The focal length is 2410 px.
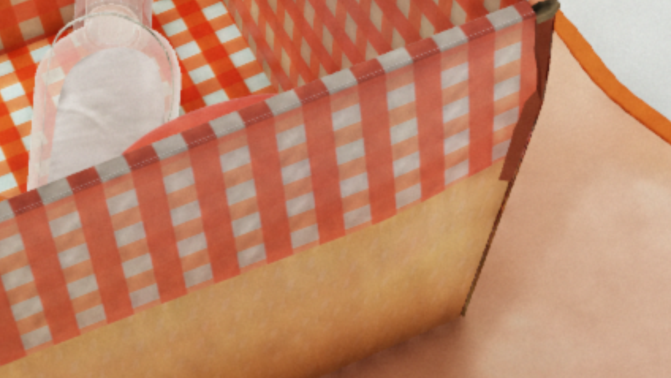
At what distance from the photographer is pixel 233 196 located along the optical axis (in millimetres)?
432

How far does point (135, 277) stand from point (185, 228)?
14 millimetres

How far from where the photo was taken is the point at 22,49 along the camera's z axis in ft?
1.93

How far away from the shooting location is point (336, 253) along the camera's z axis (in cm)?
46.0

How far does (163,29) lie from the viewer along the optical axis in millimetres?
583

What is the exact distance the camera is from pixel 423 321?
50.8cm

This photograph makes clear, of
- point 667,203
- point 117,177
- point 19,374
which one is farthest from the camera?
point 667,203

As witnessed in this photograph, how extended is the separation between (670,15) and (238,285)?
16.8 centimetres

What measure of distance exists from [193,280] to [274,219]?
0.02m

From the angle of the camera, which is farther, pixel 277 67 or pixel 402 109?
pixel 277 67

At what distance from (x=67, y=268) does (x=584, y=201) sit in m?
0.15

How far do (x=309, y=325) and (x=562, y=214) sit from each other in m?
0.08

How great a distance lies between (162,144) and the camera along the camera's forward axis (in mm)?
416

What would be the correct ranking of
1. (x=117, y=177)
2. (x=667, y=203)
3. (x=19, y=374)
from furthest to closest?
(x=667, y=203) > (x=19, y=374) > (x=117, y=177)

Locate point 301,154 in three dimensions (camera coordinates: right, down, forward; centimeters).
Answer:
(-0.6, -0.6, 43.1)

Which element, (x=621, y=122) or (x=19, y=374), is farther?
(x=621, y=122)

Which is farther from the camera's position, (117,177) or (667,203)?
(667,203)

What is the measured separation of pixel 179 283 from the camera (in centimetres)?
44.7

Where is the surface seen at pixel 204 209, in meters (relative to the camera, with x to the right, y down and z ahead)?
(-0.023, 0.004, 0.432)

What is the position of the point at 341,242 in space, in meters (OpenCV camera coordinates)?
(0.001, 0.010, 0.458)

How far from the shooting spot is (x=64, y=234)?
0.42 m

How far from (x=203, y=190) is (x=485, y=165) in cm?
6.3

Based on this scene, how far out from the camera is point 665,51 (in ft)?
1.87
